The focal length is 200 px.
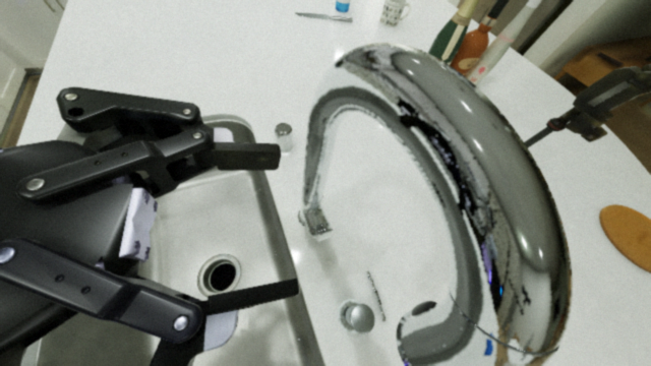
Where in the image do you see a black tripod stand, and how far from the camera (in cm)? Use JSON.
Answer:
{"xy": [616, 84], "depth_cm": 32.4}

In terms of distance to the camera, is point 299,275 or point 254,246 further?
point 254,246

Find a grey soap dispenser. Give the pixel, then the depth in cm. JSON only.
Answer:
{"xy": [363, 316], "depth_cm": 30.3}

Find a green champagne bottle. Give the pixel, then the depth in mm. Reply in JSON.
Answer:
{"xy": [455, 38], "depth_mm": 630}

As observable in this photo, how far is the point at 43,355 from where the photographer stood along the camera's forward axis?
31.9cm

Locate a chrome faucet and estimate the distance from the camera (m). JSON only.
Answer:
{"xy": [517, 255], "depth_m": 0.067}

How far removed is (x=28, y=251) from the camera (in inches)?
2.60

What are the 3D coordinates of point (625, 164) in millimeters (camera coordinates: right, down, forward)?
(985, -62, 669)

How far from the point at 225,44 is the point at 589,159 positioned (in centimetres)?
130.0

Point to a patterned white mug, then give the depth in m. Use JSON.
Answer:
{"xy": [392, 20], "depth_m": 0.941}

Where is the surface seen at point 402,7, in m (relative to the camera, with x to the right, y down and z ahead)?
(0.341, -0.780, 0.905)

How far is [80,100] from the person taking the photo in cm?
9.8

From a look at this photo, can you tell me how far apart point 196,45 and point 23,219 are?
0.890 metres

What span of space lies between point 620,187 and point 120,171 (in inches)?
43.74

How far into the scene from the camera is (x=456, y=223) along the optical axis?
0.081m

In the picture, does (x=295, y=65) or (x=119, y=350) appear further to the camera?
(x=295, y=65)

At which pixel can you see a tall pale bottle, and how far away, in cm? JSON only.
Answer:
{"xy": [490, 58], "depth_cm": 68.4}

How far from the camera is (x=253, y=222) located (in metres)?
0.674

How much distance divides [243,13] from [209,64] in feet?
1.260

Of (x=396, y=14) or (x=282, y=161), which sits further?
(x=396, y=14)

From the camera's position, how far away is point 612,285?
458 mm

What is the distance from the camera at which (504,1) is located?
578mm

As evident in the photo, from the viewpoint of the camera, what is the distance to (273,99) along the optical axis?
0.631 m
